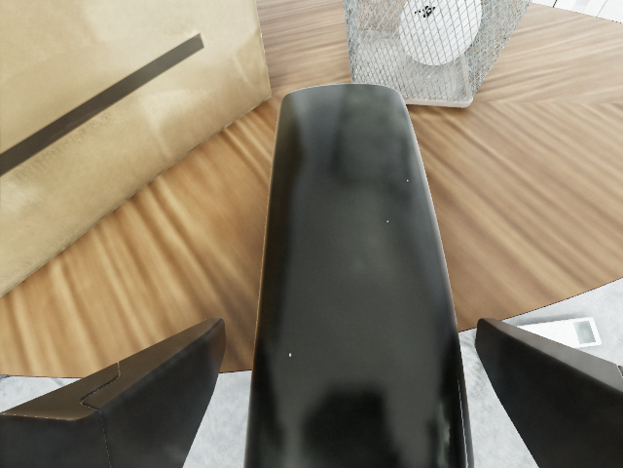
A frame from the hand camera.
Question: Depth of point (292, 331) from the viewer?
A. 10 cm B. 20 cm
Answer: A

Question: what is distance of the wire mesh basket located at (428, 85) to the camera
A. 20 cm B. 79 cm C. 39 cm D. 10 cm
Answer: A

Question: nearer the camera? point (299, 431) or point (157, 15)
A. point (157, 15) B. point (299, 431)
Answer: B

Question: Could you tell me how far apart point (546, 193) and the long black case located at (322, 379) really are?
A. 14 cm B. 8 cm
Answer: A

